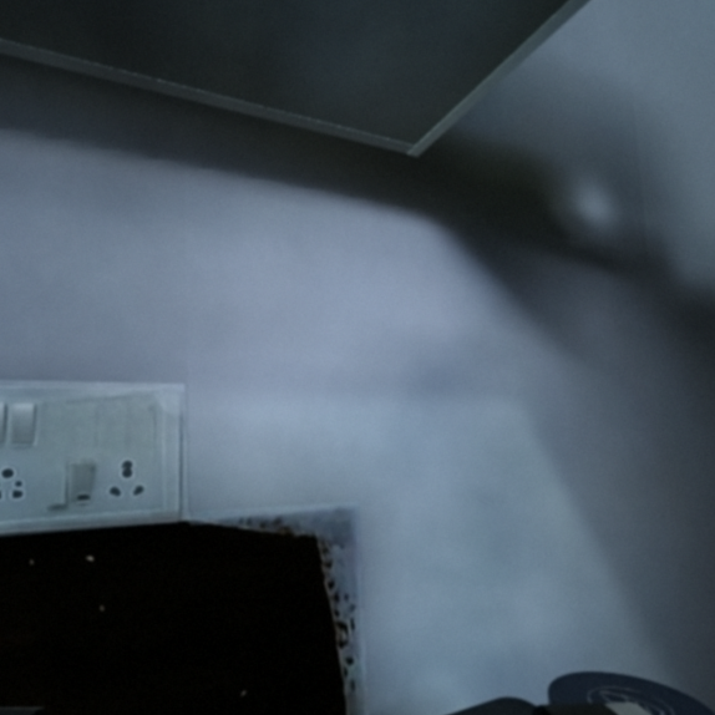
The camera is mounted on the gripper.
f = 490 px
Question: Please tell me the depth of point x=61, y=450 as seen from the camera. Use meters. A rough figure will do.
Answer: That's 0.44 m.

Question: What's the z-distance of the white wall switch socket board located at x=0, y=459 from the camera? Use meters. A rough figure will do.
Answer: It's roughly 0.41 m from the lens.

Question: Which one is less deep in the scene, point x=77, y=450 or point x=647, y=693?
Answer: It looks like point x=647, y=693 is nearer.

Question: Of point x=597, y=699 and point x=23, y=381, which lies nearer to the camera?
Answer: Pretty sure it's point x=597, y=699.

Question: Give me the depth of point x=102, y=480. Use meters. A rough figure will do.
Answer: 0.46 m, roughly.

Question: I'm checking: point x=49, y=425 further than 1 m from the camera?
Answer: no

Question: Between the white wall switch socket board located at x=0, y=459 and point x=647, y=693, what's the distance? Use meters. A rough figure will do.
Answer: My estimate is 0.55 m.

